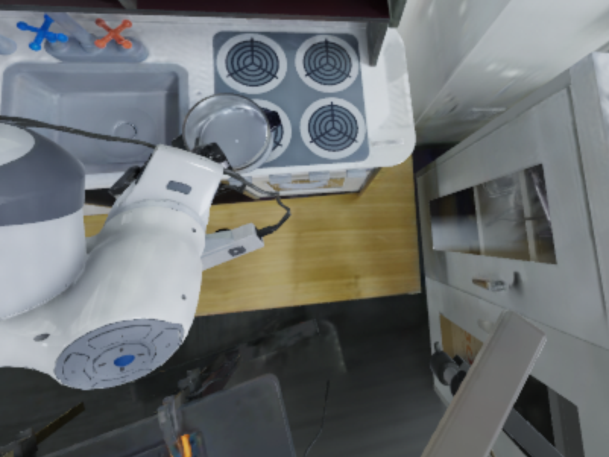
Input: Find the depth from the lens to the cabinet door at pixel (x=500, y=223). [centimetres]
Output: The depth is 71.2 cm.
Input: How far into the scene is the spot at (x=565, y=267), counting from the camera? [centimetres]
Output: Estimated at 49.6 cm.
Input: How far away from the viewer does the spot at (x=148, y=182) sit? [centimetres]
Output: The depth is 38.4 cm.
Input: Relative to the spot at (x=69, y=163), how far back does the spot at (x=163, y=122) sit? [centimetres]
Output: Around 40.9 cm deeper.
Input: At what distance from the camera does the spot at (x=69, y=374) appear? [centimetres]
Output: The spot at (x=69, y=374) sits about 30.3 cm away.
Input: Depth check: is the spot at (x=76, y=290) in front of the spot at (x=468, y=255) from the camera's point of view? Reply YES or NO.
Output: YES
